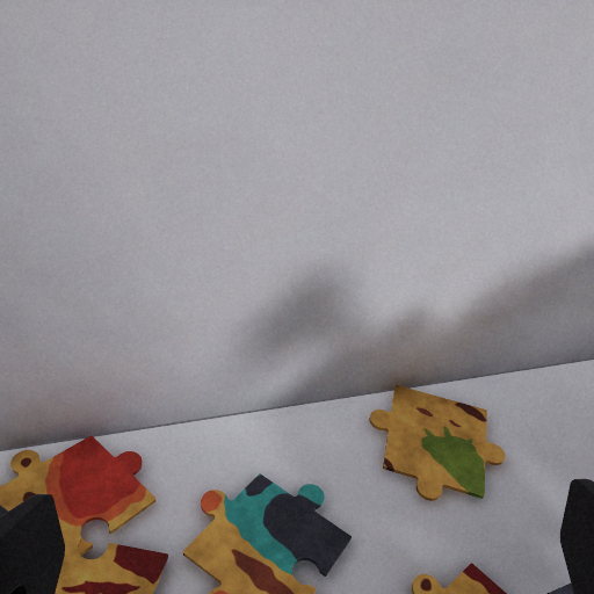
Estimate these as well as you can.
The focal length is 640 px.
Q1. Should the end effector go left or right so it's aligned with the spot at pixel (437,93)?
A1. Right.

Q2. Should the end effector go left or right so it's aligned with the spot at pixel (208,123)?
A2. Left.

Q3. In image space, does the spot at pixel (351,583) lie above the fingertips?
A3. No.

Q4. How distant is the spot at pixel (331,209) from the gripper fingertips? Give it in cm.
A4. 18.5 cm.

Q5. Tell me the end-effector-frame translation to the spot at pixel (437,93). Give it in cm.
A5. 5.0 cm to the right, 4.5 cm up, 18.4 cm forward.

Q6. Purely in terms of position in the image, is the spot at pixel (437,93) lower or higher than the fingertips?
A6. Higher.

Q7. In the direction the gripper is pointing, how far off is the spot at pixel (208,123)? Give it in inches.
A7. 6.1 in.

